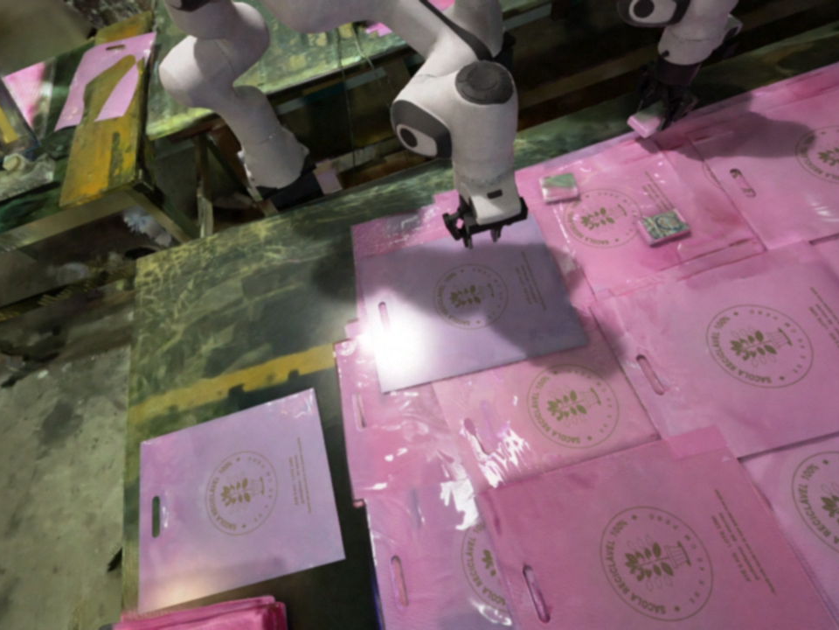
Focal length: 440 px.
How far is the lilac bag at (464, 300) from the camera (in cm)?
92.0
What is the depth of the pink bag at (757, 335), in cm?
77.4
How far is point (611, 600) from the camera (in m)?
0.671
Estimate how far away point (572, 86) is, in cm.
169.9
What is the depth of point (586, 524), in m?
0.715
